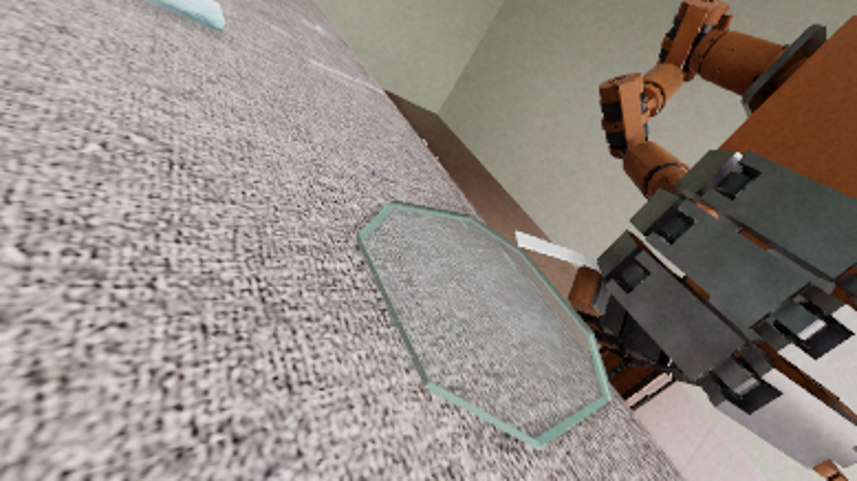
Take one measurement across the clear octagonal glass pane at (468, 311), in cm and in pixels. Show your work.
True span ≈ 13.6 cm
Endpoints: (383, 209), (568, 429)
Apparent span = √((568 - 383)² + (429 - 209)²) = 287 px
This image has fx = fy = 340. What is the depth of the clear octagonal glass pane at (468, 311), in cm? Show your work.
Depth = focal length · true span / apparent span = 340 · 13.6 / 287 = 16.1 cm
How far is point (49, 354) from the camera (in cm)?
7.5
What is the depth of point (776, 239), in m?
0.159
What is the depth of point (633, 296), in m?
0.196
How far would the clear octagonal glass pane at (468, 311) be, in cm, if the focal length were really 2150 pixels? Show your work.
Depth = focal length · true span / apparent span = 2150 · 13.6 / 287 = 101.9 cm
